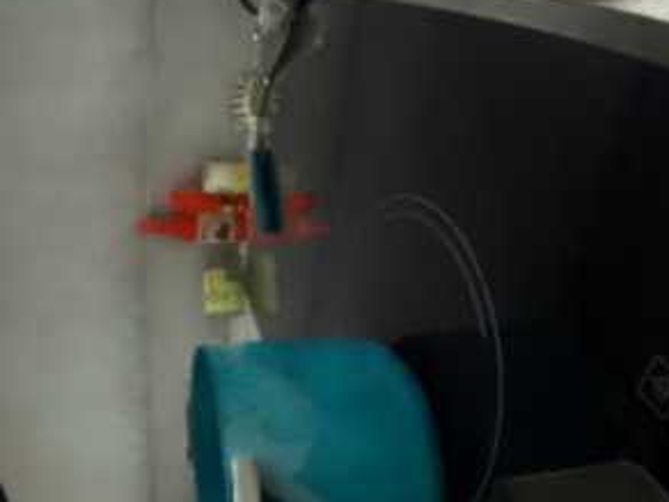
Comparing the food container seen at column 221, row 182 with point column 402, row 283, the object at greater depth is the food container seen at column 221, row 182.
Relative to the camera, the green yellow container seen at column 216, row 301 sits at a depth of 53.2 cm.
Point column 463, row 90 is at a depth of 17.7 cm.
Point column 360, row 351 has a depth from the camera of 20.4 cm.
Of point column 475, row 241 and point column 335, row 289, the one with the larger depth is point column 335, row 289.
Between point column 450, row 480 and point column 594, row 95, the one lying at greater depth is point column 450, row 480.
